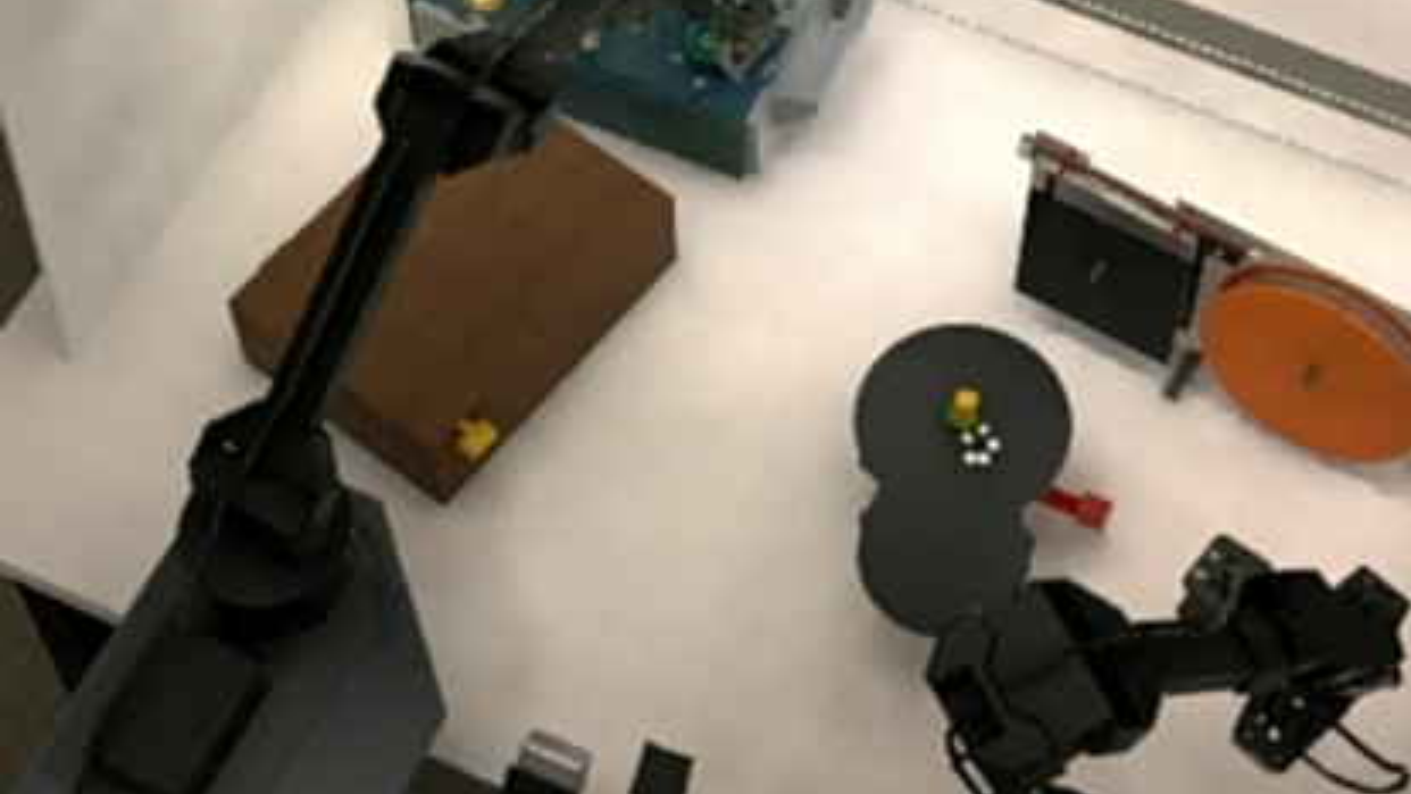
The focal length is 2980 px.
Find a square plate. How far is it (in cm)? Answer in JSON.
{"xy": [1054, 260], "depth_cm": 233.5}
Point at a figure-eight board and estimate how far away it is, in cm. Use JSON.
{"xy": [976, 546], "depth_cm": 219.4}
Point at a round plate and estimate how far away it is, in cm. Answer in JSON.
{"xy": [1364, 410], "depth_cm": 226.6}
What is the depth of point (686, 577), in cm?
227.8
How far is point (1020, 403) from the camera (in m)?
2.26
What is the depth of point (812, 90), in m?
2.44
